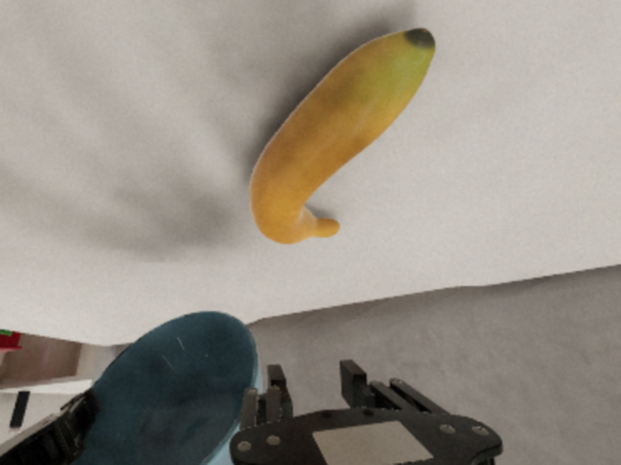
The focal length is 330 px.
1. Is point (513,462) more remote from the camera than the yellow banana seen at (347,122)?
Yes.
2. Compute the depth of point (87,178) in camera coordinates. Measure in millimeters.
Its depth is about 203 millimeters.
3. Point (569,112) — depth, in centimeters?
It's about 24 centimeters away.
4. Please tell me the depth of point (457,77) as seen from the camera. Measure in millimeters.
Depth: 197 millimeters.
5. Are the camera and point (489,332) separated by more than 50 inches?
No.
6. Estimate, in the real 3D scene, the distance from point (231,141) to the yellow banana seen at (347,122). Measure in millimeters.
It's about 81 millimeters.
